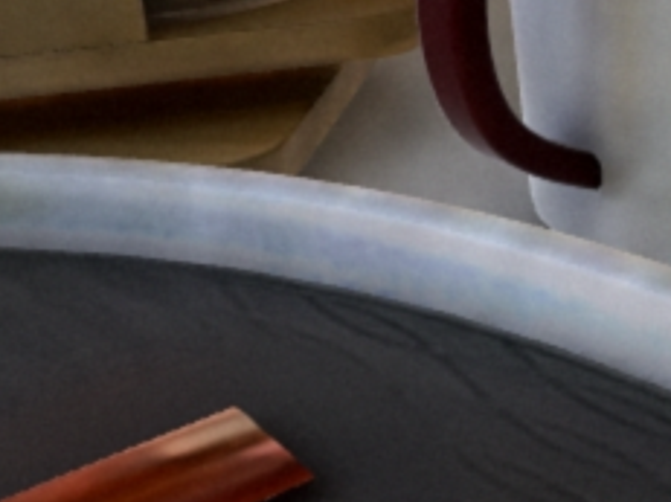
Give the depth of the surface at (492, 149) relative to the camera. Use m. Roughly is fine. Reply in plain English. About 0.25 m.
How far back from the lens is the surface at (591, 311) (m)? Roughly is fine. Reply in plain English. It's 0.20 m away.
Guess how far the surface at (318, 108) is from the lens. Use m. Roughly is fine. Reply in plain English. Depth: 0.34 m.
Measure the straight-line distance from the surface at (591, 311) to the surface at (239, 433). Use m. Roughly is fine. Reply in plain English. Around 0.05 m, point to point.
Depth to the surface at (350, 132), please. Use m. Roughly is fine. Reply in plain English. Approximately 0.35 m.
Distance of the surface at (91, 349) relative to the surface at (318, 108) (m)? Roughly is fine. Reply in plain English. Roughly 0.13 m.
